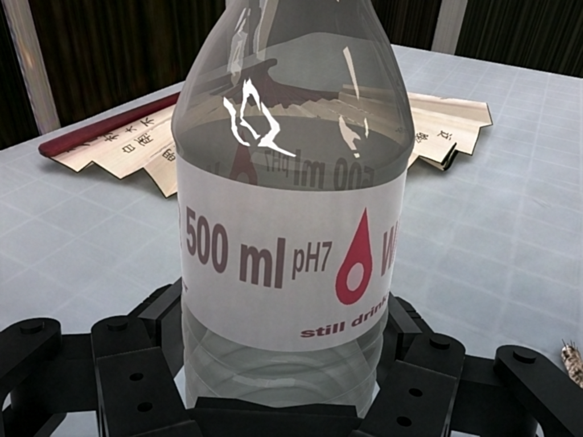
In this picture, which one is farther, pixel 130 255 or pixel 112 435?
pixel 130 255

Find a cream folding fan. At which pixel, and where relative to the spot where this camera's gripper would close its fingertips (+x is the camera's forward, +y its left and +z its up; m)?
(114, 137), offset (0.284, 0.169, 0.108)

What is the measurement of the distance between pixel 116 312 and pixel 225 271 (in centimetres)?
20.1

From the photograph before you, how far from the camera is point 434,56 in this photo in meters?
0.805

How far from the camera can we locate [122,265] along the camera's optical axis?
12.08 inches

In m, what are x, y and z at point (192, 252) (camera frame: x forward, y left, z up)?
(0.106, 0.023, -0.008)

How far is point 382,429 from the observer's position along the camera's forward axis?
7.3 centimetres

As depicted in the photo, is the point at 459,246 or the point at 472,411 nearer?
the point at 472,411

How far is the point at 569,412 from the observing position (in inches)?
3.46

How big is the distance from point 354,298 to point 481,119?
0.494 m

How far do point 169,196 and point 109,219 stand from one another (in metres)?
0.051

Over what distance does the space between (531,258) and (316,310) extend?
0.968 ft

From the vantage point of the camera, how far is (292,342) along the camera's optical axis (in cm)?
10.3

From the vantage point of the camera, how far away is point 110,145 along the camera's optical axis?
431mm

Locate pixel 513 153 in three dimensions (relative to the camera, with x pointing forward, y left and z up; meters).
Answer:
(0.487, -0.239, 0.069)

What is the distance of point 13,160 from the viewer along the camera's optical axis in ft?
1.370

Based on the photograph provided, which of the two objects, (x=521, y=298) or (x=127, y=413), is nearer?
(x=127, y=413)

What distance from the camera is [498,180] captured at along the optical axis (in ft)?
1.429
